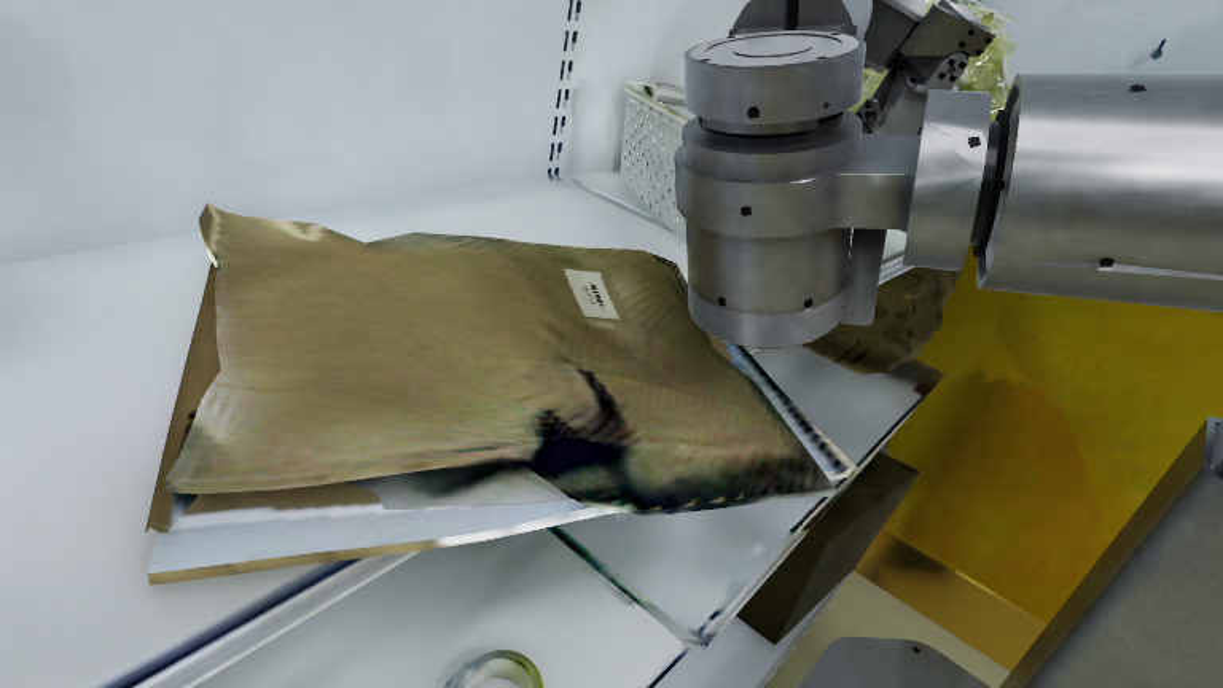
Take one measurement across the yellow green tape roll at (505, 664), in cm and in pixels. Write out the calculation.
Physical size: about 7.5 cm
Edges: (457, 668), (538, 668)
Size in the image = 538 - 457 = 81 px
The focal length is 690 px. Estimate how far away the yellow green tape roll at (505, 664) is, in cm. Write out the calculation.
Depth = focal length * physical size / size in the image = 690 * 7.5 / 81 = 63.9 cm
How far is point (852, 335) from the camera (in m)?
1.31
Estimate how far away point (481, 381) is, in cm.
31.5
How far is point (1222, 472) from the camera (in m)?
0.58
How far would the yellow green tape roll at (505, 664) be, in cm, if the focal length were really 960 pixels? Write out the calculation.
Depth = focal length * physical size / size in the image = 960 * 7.5 / 81 = 88.9 cm
